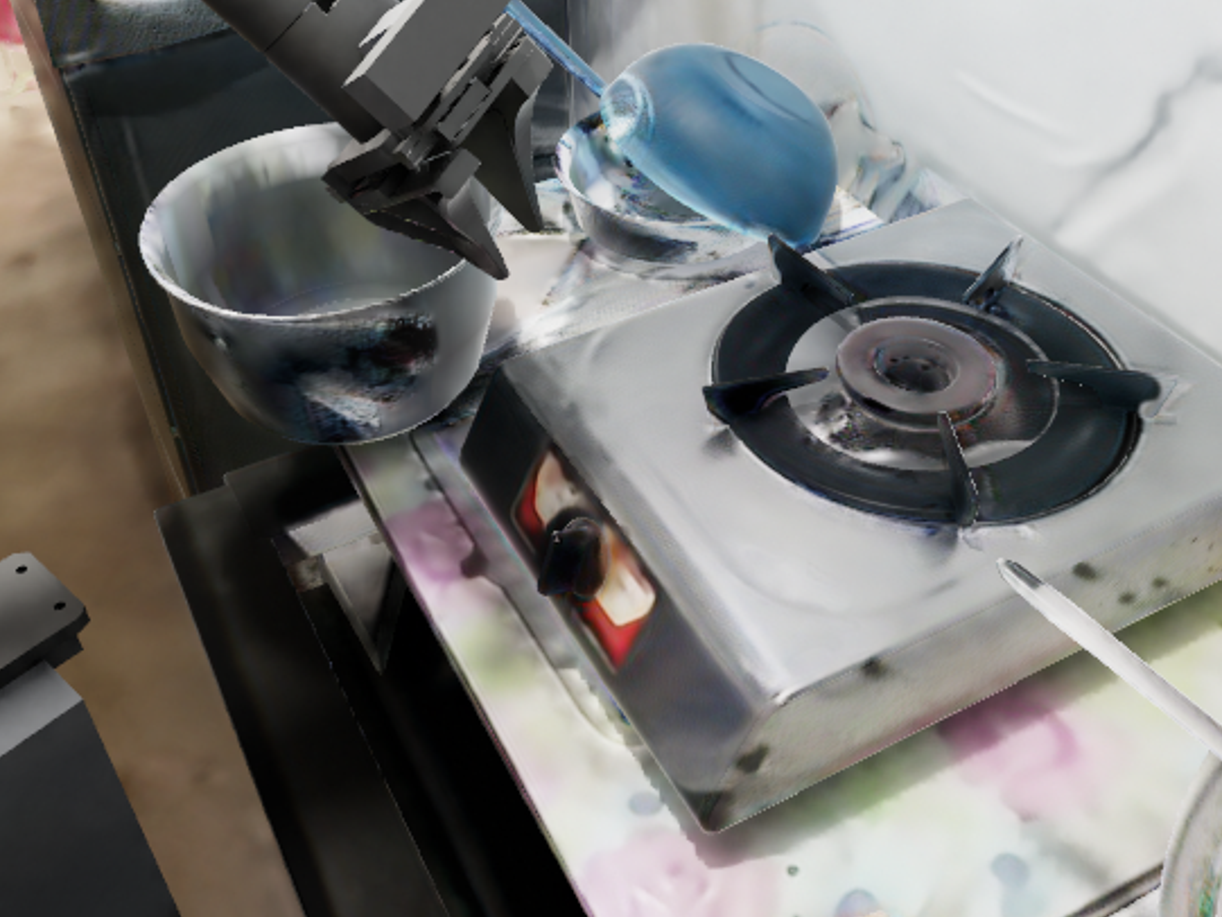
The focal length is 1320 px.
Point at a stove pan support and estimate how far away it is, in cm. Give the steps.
Location: (1085, 382)
Edges: (765, 290), (1120, 467)
Size in pixels = √((1120 - 765)² + (467 - 290)²) = 397 px
Physical size ≈ 21.6 cm
Distance = focal length × physical size / size in pixels = 1320 × 21.6 / 397 = 71.8 cm
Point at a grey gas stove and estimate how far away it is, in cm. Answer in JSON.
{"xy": [834, 665], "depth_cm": 56.0}
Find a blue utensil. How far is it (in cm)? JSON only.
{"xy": [694, 134], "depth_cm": 88.6}
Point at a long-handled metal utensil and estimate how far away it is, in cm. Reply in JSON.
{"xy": [1044, 599], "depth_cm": 50.7}
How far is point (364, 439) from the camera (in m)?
0.806
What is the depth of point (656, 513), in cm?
63.3
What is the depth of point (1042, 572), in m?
0.596
